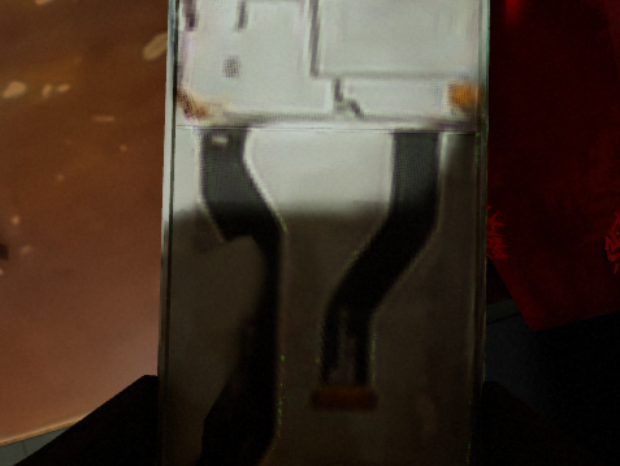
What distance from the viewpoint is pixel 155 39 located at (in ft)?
0.565

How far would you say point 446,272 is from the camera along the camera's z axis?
4.20 inches

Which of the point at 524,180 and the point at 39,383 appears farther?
the point at 39,383

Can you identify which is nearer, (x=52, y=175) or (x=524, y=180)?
(x=524, y=180)

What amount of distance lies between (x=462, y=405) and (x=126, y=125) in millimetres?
140

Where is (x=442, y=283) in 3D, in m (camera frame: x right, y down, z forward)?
(0.029, 0.011, 0.107)

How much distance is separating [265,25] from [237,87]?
0.015 m

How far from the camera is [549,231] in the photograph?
6.04 inches

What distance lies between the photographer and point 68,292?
17.5 centimetres

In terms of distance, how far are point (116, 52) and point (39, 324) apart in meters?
0.099

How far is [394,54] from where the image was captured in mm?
107

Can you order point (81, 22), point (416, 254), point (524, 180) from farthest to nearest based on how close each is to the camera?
1. point (81, 22)
2. point (524, 180)
3. point (416, 254)

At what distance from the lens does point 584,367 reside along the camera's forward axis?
1.511 ft

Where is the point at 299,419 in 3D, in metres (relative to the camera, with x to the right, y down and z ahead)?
(-0.002, 0.040, 0.108)

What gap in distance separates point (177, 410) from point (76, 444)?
0.032 meters

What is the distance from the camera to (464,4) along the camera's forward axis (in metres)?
0.106

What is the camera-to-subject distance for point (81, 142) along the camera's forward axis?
174 millimetres

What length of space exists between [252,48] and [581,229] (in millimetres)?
114

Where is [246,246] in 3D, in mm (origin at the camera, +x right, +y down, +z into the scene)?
(-14, 3, 108)

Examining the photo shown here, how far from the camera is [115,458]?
0.287 feet

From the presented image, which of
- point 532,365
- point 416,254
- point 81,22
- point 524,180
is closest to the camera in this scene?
point 416,254

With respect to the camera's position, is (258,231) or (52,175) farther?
(52,175)
